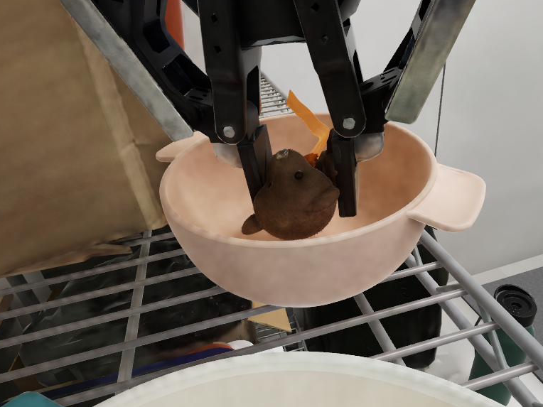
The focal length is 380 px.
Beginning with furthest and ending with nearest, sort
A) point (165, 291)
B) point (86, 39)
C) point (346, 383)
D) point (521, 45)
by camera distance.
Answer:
point (521, 45)
point (165, 291)
point (86, 39)
point (346, 383)

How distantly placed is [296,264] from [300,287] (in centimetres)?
1.2

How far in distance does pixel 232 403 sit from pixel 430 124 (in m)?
0.910

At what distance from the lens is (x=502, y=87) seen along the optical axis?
0.868 metres

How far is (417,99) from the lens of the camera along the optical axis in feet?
0.387

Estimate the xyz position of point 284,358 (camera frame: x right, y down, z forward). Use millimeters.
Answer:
(3, 30, 72)

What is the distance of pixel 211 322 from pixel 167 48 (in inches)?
4.48

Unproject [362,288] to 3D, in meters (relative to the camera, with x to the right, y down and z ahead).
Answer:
(0.034, 0.032, 0.140)

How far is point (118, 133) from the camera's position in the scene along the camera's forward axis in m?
0.204

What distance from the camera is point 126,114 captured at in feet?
0.666

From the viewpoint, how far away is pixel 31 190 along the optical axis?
20.1cm

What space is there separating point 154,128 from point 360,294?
5.49 inches

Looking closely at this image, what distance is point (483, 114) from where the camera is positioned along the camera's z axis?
89.1 cm

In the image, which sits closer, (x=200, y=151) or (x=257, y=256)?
(x=257, y=256)

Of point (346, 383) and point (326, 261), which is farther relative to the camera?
point (326, 261)

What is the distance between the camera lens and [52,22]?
0.181 m

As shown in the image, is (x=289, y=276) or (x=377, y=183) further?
(x=377, y=183)

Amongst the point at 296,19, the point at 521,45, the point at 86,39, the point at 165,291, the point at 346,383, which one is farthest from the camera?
the point at 521,45

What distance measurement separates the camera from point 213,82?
13.6 centimetres

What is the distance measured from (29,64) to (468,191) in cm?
20.0

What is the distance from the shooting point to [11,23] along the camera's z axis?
0.581 feet

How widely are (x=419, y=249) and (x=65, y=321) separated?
2.288ft

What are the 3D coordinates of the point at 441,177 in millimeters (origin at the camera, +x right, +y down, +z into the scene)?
(66, -10, 143)
